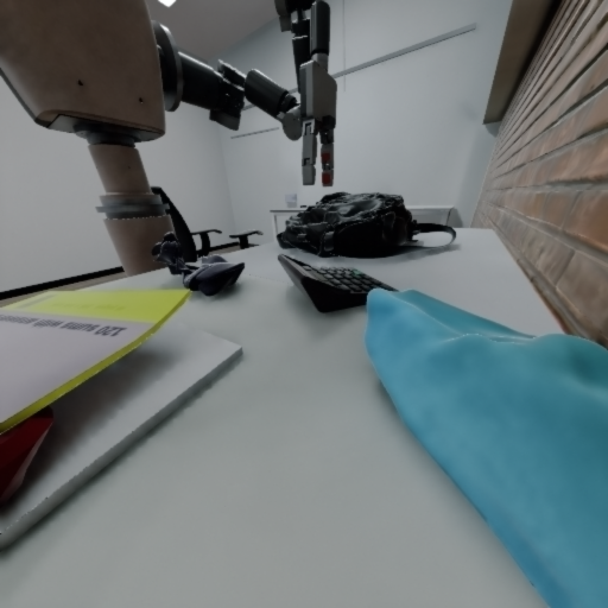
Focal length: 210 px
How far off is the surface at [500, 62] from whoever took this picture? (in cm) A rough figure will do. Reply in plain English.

I'd estimate 106 cm.

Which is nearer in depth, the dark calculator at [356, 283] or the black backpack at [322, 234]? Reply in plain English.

The dark calculator is the nearer one.

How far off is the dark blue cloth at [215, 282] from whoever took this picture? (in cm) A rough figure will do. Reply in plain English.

Close to 30 cm.

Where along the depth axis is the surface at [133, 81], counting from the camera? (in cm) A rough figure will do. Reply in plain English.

Estimated at 46 cm.

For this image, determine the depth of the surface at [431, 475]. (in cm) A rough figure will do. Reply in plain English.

Roughly 10 cm from the viewpoint.

